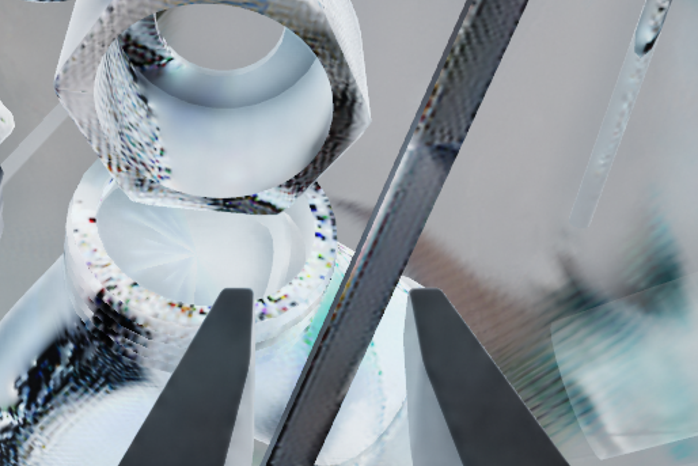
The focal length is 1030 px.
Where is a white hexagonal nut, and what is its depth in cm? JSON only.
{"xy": [284, 132], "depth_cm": 18.1}
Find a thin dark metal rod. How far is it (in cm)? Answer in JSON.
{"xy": [410, 184], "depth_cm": 17.1}
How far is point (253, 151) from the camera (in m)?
0.18
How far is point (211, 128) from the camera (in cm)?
18.8
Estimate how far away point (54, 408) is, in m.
0.19
